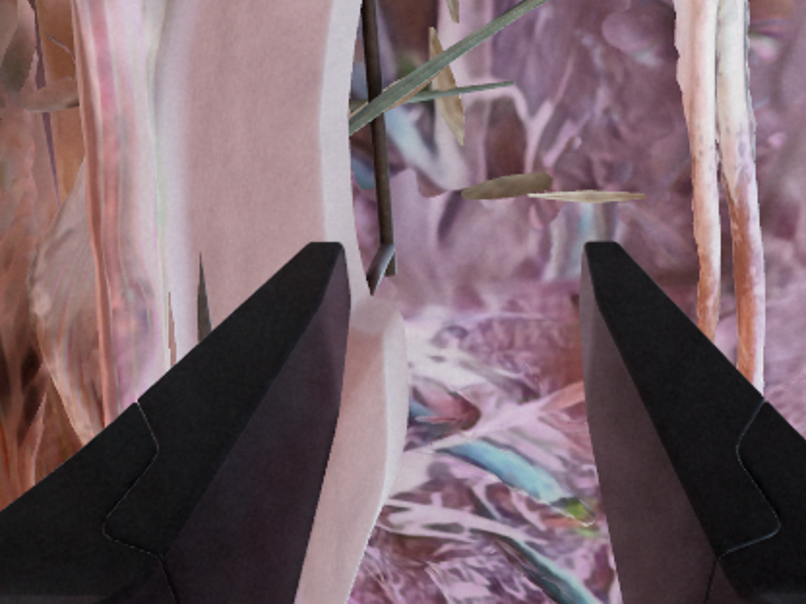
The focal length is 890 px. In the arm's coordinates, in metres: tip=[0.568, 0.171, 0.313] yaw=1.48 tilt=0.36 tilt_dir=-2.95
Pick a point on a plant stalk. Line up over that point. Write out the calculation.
Plant stalk: at (698, 18)
Going straight down, the gripper lands at: (561, 52)
Gap right in the picture ≈ 0.063 m
Gap up in the picture ≈ 0.018 m
Picture right, in the arm's axes = (cos(yaw), sin(yaw)) = (cos(1.48), sin(1.48)) = (0.091, 0.996)
Picture up, in the arm's axes = (-sin(yaw), cos(yaw)) = (-0.996, 0.091)
Move = gap right × picture right + gap up × picture up = 0.063 × (0.091, 0.996) + 0.018 × (-0.996, 0.091) = (-0.012, 0.064) m
Target = tip + move = (0.568, 0.171) + (-0.012, 0.064) = (0.556, 0.235) m
Length of the move = √((-0.012)² + 0.064²) = 0.065 m
Already lined up (within 0.02 m)? 0.065 ≥ 0.02, so no
